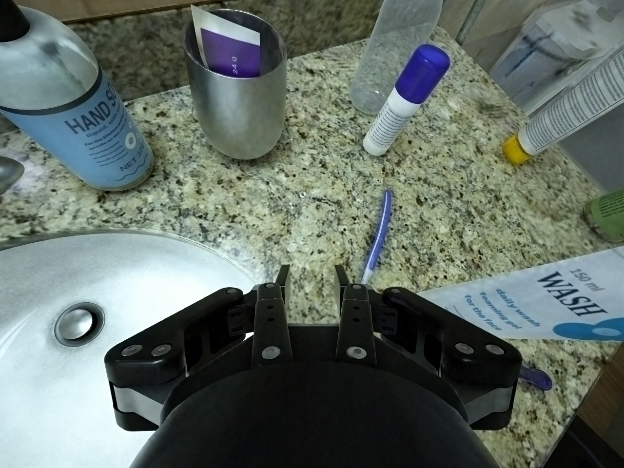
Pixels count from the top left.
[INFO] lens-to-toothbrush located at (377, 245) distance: 10.6 inches
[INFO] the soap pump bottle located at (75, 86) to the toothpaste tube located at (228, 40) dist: 3.9 inches
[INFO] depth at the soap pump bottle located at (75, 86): 6.1 inches
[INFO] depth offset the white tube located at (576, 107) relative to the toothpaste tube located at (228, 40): 5.2 inches
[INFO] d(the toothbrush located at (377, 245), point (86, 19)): 13.0 inches
